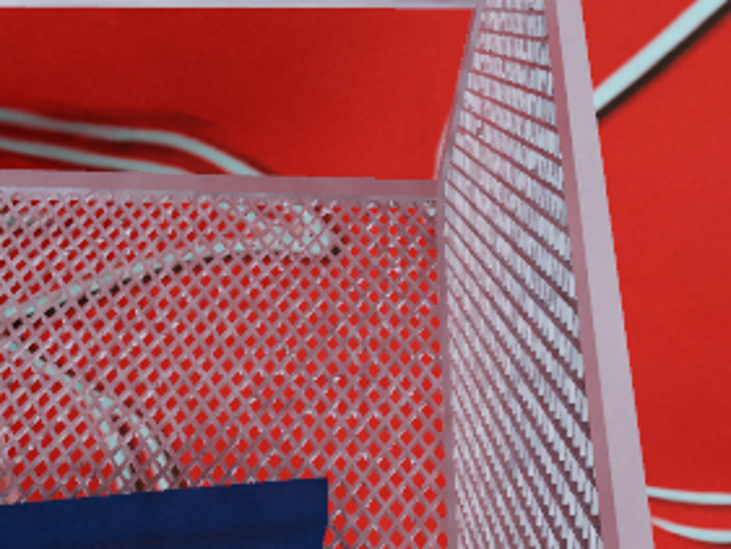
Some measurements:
Query: Find the real distance, not the image one, between the spot at pixel (27, 136) and the white wire basket at (513, 196).
Result: It's about 18.7 cm.
Query: Find the real distance, not the image one, between the spot at pixel (727, 123) and the spot at pixel (552, 308).
Result: It's about 20.1 cm.
Query: Find the real distance, not the image one, between the spot at pixel (638, 487) and the spot at pixel (568, 27).
Result: It's about 6.9 cm.
Query: Find the real distance, not the image one, between the spot at pixel (430, 53) and the spot at pixel (643, 308).
Result: It's about 10.2 cm.
Query: Check whether the distance from the camera to the white wire basket at (513, 196) exceeds 10 cm.
Result: yes
Query: What's the depth to the spot at pixel (552, 308)?
Result: 18.8 cm, roughly.
Query: How far does the spot at pixel (27, 136) lie from the point of view of this shot?
Result: I'd say 37.8 cm.
Query: Give me the depth of the spot at pixel (727, 123).
Result: Its depth is about 37.5 cm.
